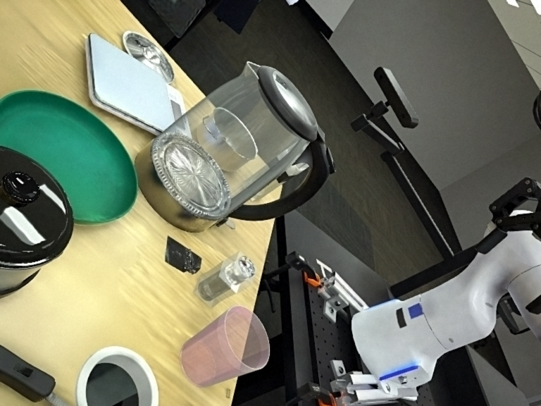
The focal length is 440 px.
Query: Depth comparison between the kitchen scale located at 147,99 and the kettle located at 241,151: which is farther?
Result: The kitchen scale is the more distant one.
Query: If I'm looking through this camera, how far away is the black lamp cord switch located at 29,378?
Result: Roughly 14.1 inches.
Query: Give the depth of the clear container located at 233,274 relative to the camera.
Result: 22.3 inches, roughly.
